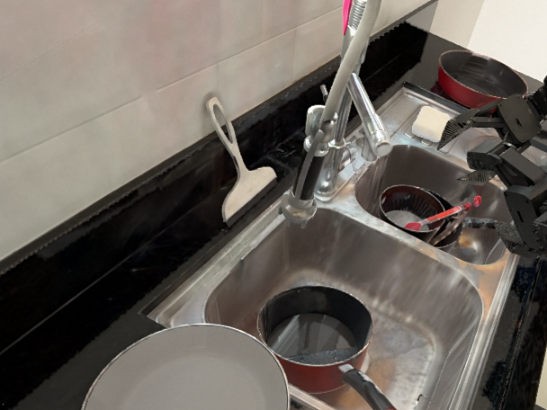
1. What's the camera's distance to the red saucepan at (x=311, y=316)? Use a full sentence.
The red saucepan at (x=311, y=316) lies at roughly 82.3 cm from the camera.
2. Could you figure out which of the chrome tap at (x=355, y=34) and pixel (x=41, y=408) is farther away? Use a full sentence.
Between the chrome tap at (x=355, y=34) and pixel (x=41, y=408), the greater distance from the camera belongs to pixel (x=41, y=408).
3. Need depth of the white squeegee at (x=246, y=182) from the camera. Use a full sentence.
Looking through the camera, the white squeegee at (x=246, y=182) is about 75.1 cm away.
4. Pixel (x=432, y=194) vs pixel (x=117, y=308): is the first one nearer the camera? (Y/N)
N.
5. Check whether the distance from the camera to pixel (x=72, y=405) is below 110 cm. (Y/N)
Y.
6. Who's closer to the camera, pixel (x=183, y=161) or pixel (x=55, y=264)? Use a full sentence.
Between pixel (x=183, y=161) and pixel (x=55, y=264), the lens is nearest to pixel (x=55, y=264).
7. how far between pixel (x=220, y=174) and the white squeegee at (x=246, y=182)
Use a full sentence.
In the real scene, pixel (x=220, y=174) and the white squeegee at (x=246, y=182) are separated by 5.0 cm, point to point.
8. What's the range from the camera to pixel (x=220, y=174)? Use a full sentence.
The z-distance from the camera to pixel (x=220, y=174) is 77.8 cm.
